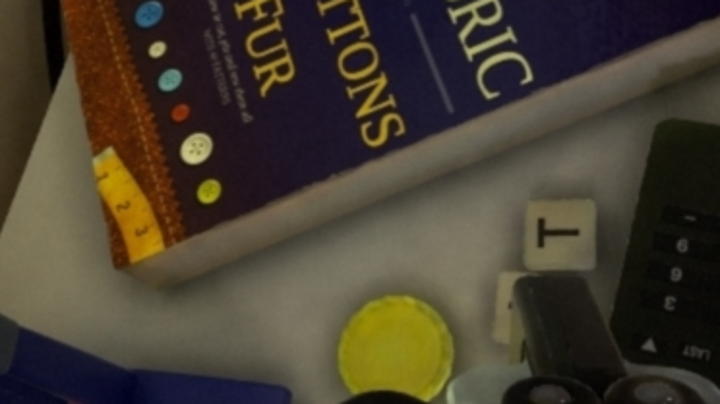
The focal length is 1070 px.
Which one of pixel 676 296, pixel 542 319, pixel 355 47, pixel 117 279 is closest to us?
pixel 542 319

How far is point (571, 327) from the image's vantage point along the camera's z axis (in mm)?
149

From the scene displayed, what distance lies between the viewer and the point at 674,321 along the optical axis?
0.843ft

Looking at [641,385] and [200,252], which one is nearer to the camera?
[641,385]

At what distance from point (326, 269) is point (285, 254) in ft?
0.047

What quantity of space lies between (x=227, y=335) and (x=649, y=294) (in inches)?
4.88

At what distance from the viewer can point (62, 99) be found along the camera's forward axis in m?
0.369

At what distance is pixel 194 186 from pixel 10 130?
0.154 meters

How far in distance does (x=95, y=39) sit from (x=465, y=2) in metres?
0.119

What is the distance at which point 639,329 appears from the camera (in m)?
0.258

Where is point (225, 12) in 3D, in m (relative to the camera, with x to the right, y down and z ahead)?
(-0.042, -0.059, 0.327)

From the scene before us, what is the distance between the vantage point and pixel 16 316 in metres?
0.340

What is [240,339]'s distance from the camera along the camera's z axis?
1.034 ft

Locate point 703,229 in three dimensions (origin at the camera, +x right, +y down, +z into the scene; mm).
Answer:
(84, 7, 263)

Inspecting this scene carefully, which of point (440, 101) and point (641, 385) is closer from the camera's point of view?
point (641, 385)

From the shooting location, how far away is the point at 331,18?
12.42 inches

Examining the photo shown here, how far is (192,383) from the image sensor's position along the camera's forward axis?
0.295 metres
